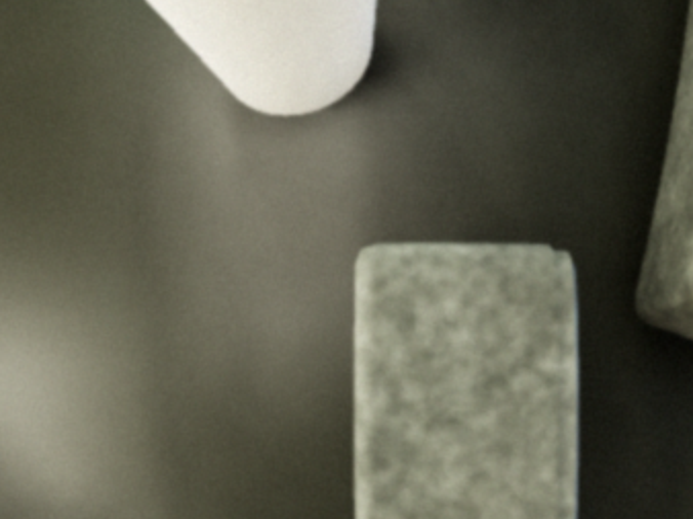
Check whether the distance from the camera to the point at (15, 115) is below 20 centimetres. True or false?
True
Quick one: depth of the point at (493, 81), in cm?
Its depth is about 14.7 centimetres.
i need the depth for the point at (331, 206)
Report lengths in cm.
Around 14.4 centimetres.
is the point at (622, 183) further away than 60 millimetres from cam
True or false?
True
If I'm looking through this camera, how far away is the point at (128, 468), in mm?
136 millimetres.
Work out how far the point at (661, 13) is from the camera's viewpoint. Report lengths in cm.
About 14.7 centimetres from the camera.
